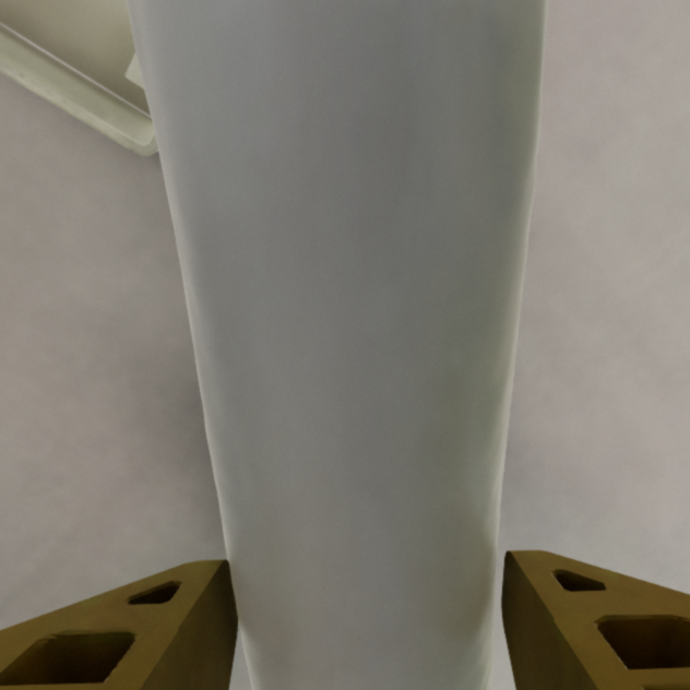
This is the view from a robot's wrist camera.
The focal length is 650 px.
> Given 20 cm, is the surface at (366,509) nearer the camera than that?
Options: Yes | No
Yes
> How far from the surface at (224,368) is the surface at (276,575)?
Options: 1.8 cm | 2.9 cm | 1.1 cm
2.9 cm
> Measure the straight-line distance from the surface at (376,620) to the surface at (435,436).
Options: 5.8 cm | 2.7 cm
2.7 cm
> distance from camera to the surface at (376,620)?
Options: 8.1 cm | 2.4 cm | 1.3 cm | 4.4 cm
8.1 cm
